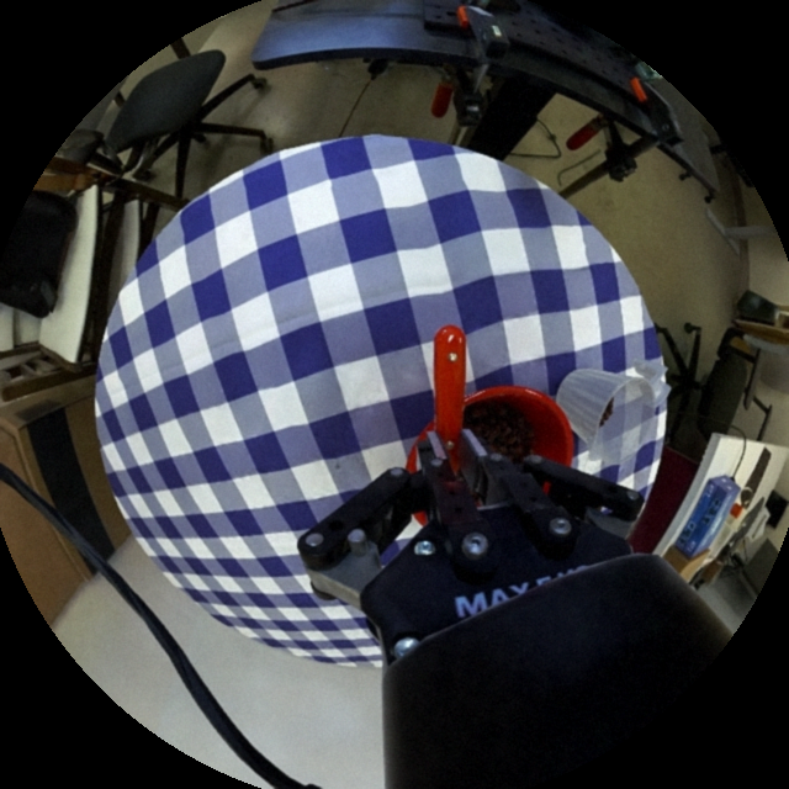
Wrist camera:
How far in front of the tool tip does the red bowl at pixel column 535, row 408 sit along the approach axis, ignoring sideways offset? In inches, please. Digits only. 2.9
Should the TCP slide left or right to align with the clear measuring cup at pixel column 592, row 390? right
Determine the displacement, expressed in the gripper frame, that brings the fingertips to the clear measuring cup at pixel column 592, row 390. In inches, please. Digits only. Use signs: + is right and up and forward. 5.7, 0.8, 1.9
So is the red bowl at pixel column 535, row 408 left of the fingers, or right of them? right
